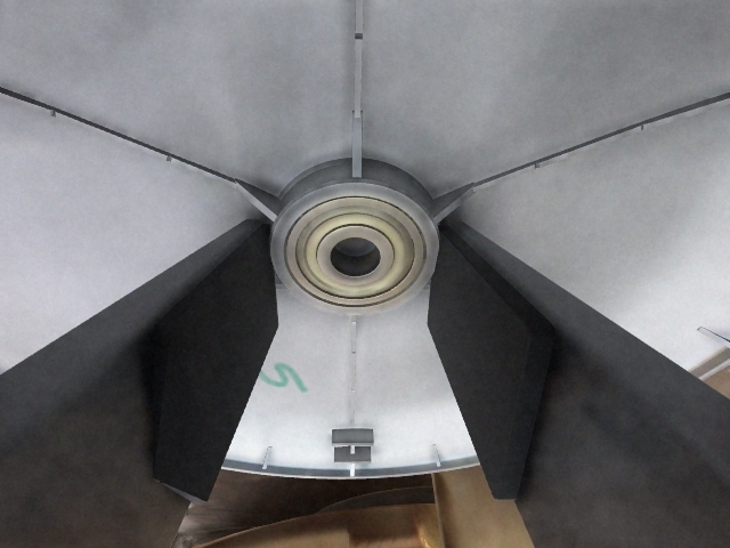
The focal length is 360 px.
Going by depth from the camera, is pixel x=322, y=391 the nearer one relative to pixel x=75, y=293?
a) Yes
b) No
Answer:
b)
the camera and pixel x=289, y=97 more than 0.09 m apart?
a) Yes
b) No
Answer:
b)
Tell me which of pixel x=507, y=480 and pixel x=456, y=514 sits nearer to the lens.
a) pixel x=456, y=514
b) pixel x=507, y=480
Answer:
b)
